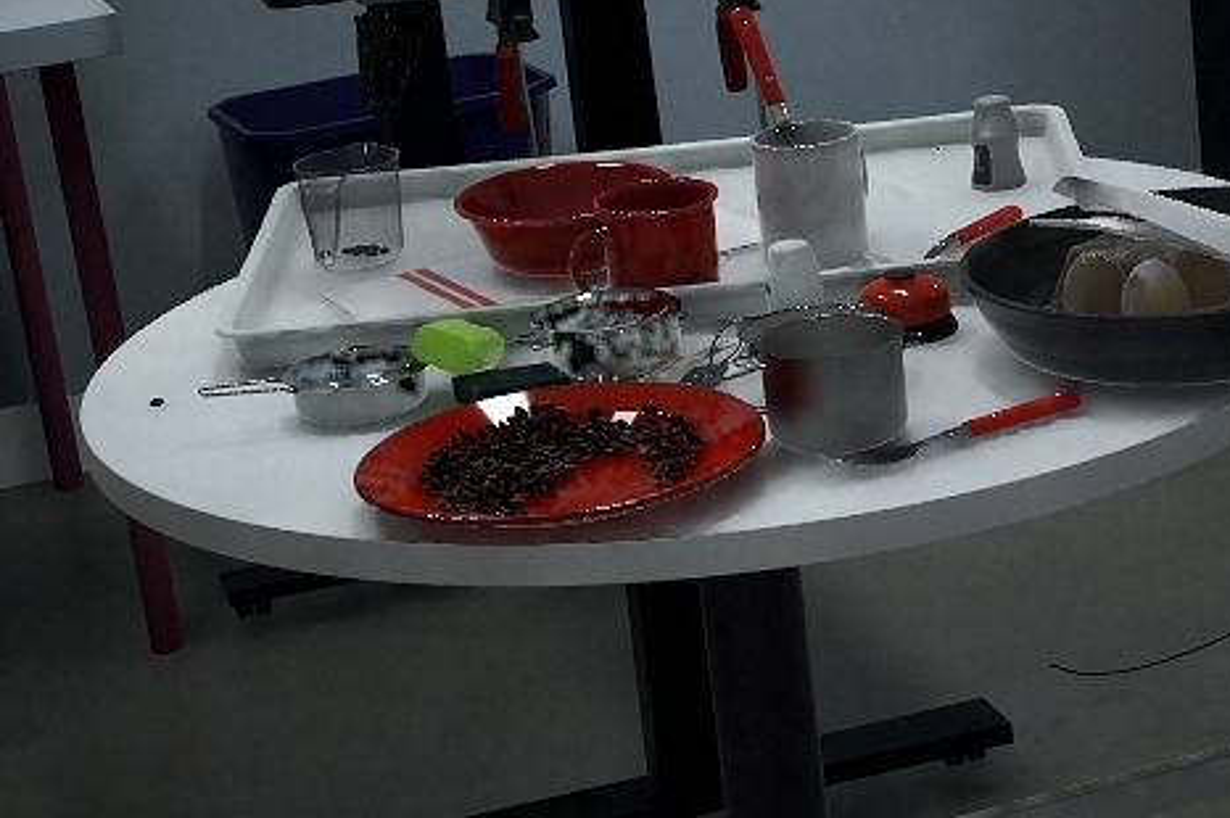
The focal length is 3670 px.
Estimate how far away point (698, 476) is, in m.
2.233
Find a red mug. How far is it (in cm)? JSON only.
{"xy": [637, 217], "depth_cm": 259.0}
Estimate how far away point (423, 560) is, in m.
2.226
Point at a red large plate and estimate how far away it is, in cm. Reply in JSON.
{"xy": [729, 441], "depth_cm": 229.2}
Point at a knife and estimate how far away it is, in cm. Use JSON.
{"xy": [774, 96], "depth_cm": 273.3}
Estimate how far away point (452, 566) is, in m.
2.219
